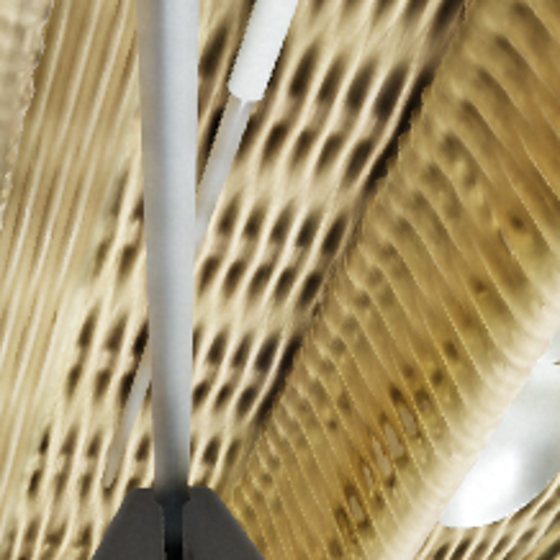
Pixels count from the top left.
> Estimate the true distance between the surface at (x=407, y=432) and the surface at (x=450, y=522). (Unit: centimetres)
8.6 centimeters
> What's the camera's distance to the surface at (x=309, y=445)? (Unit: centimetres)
24.1 centimeters
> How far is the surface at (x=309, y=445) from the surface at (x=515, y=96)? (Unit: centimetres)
9.0 centimeters
